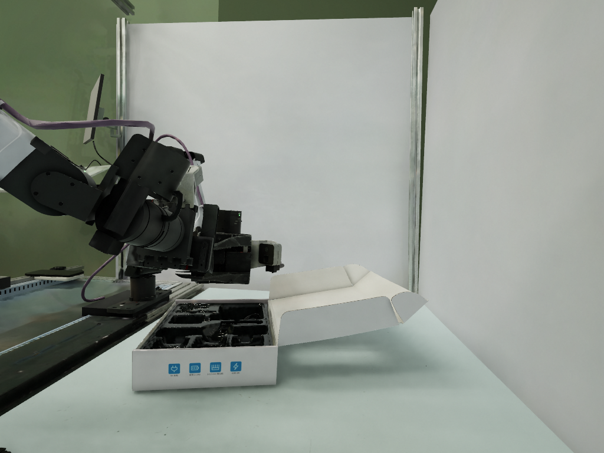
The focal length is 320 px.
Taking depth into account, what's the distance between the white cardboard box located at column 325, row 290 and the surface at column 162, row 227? 472 mm
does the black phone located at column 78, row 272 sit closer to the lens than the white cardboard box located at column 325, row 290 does Nope
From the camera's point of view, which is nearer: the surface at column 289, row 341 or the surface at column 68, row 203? The surface at column 68, row 203
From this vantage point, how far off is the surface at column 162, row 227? 400 mm
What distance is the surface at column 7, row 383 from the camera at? 480 mm
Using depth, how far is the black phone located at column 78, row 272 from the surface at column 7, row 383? 680 mm
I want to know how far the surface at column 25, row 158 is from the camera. 314 mm
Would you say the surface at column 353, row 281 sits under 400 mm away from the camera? Nope
